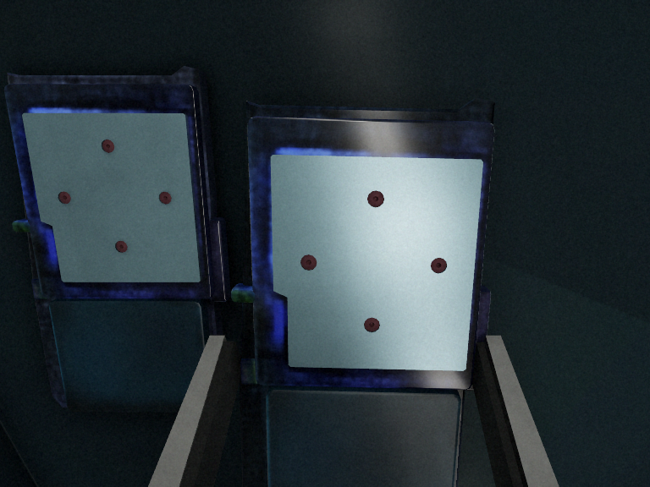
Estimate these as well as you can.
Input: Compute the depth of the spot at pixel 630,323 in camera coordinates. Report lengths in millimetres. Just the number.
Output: 149
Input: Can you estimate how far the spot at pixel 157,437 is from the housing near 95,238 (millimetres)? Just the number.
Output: 88
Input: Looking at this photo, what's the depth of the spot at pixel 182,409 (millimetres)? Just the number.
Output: 99
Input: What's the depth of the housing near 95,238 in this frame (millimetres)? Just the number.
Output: 144
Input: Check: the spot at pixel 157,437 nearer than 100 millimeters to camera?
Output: No.
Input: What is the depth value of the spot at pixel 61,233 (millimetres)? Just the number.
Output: 144
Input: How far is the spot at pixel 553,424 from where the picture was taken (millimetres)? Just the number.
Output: 161
